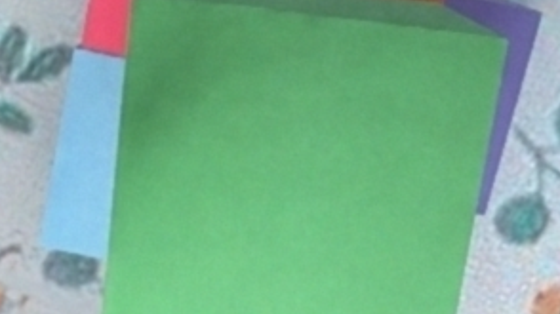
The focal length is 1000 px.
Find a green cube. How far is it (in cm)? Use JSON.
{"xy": [225, 231], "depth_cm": 19.6}
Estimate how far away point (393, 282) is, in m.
0.20
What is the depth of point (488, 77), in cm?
18.9
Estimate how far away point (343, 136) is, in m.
0.19
